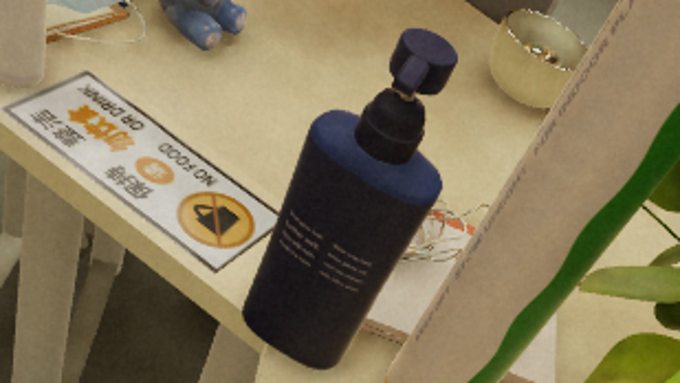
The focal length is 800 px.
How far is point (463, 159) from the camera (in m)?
0.775
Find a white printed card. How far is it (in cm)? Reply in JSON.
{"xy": [144, 157], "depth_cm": 60.0}
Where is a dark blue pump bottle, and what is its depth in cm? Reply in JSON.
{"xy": [368, 179], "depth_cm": 42.4}
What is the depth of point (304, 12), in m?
0.827
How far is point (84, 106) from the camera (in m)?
0.608
